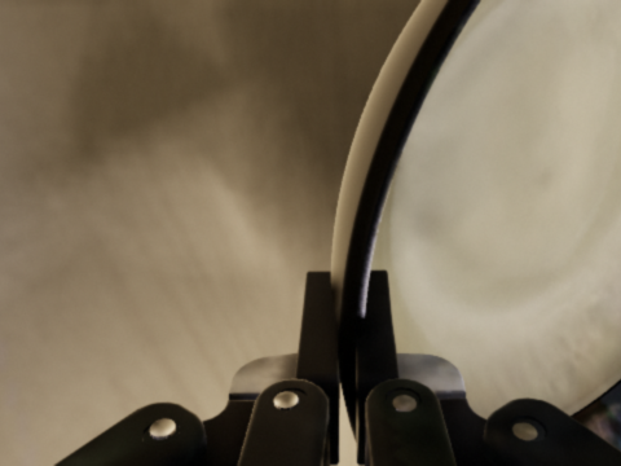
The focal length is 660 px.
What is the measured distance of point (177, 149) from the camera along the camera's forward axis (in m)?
0.202

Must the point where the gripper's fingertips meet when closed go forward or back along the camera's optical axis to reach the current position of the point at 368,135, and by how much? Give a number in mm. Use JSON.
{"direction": "back", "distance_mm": 31}

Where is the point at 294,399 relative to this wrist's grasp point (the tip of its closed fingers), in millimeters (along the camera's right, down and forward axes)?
(-11, 9, -45)

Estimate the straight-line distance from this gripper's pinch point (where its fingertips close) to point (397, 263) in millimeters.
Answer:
39

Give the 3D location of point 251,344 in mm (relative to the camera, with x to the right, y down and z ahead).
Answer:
(-22, 42, 247)

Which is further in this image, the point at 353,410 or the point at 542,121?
the point at 542,121

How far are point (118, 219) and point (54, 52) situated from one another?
51mm

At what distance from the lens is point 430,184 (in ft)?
0.595

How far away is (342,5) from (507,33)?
0.058 metres

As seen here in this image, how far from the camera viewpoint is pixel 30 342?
206 mm

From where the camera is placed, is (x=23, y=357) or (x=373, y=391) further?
(x=23, y=357)

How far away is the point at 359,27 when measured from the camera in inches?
8.37

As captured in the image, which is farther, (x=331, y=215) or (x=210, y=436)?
(x=331, y=215)

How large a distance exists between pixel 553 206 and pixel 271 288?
10.2 centimetres

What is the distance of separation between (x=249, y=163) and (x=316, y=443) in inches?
5.16

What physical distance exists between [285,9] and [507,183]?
85 millimetres

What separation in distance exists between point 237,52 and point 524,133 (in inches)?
3.49

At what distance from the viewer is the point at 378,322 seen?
127mm

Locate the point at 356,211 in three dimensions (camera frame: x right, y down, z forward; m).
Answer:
(0.008, -0.004, 0.115)

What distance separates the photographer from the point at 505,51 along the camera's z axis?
0.175 m

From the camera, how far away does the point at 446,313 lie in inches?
8.13

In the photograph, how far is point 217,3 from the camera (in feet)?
0.621

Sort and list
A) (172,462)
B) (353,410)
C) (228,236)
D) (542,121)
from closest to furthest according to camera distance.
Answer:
(172,462)
(353,410)
(542,121)
(228,236)

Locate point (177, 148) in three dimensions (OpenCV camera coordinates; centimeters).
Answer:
(-4.0, -2.6, 20.2)

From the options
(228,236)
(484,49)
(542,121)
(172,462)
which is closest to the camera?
(172,462)

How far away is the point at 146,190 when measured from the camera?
0.666ft

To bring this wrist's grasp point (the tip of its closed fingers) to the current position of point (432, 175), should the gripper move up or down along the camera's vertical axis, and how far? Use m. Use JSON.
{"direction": "up", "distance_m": 0.033}
